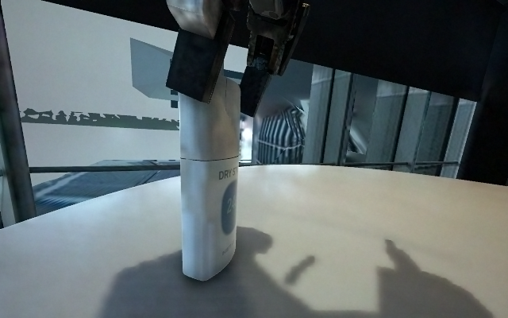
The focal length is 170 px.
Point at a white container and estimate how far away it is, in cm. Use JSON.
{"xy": [205, 189], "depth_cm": 9.1}
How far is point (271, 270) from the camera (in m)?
0.111
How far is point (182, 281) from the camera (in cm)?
10.0
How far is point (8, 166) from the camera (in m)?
0.699
